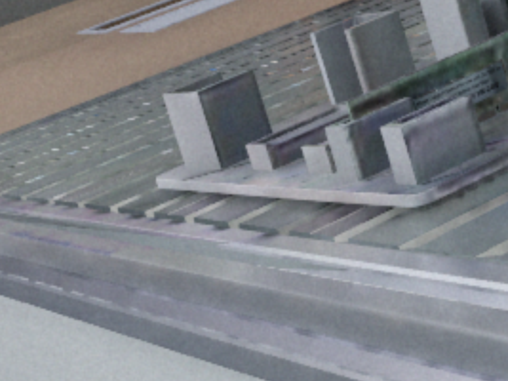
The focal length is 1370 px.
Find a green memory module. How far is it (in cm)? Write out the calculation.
Pixel: (503, 67)
Opposite edges: (460, 51), (489, 118)
Span in the image = sqrt((489 - 460)^2 + (118 - 51)^2) = 73 px
True span: about 3.1 cm
Depth = focal length * true span / span in the image = 1370 * 3.1 / 73 = 58.2 cm
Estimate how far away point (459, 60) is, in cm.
57.1
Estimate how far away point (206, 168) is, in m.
0.654
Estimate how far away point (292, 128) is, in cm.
62.6
